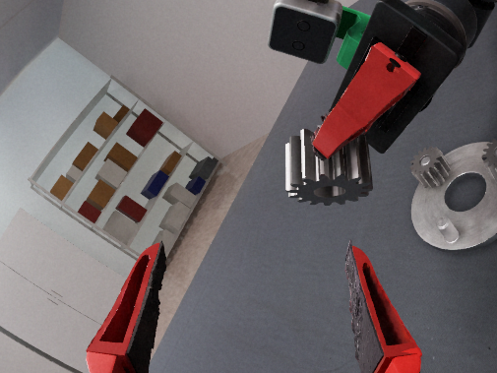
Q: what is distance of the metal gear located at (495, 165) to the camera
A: 25.9 centimetres
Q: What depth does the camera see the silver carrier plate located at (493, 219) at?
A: 25.9 centimetres
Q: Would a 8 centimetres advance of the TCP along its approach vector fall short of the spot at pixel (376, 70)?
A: no
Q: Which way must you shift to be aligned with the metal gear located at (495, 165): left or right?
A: right
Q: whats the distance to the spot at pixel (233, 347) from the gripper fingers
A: 38.0 centimetres
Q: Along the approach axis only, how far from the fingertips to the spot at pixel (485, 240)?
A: 8.3 centimetres
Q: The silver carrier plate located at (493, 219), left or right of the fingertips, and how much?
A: right by 22.6 centimetres
